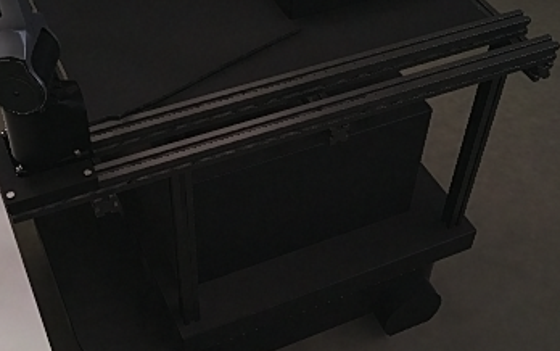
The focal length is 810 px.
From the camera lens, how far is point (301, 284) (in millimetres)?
1532

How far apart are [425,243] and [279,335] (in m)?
0.347

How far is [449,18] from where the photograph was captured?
131.5cm

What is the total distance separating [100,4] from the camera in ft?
4.292

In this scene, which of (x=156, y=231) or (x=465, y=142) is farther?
(x=156, y=231)

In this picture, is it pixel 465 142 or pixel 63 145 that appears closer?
pixel 63 145

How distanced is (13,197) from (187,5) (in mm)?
499

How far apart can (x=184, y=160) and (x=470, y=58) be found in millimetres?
463

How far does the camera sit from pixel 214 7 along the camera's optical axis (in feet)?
4.309

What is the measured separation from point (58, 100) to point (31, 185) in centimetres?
11.6

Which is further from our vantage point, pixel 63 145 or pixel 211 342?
pixel 211 342

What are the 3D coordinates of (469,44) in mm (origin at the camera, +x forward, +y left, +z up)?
(1261, -294, 204)

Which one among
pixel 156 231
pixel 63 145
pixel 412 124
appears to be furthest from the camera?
pixel 156 231

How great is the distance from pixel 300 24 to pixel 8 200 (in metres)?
0.557

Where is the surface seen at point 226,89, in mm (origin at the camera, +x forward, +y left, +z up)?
(1172, 78, 125)

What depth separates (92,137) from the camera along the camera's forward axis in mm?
1057

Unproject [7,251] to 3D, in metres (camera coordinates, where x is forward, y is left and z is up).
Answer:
(0.907, 0.308, -0.086)

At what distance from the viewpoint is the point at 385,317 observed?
167.8 cm

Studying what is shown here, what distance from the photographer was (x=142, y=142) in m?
1.091

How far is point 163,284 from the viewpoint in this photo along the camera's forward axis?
1.520 m

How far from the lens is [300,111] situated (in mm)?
1109

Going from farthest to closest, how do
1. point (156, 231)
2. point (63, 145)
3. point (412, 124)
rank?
point (156, 231)
point (412, 124)
point (63, 145)

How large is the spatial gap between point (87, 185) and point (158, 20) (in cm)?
39.8
